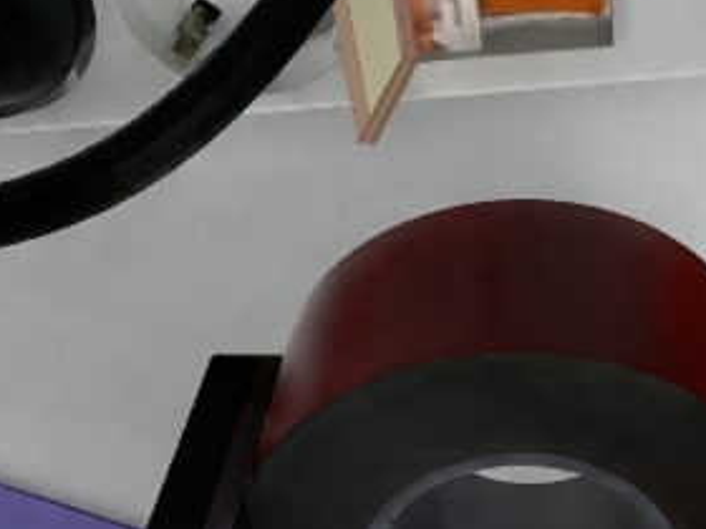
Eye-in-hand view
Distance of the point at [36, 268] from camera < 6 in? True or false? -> false
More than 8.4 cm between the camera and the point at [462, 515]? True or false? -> true
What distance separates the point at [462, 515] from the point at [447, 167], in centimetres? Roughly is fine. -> ~13 cm
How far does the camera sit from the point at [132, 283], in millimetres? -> ~282 mm
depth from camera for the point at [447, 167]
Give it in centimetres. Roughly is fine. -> ~25 cm
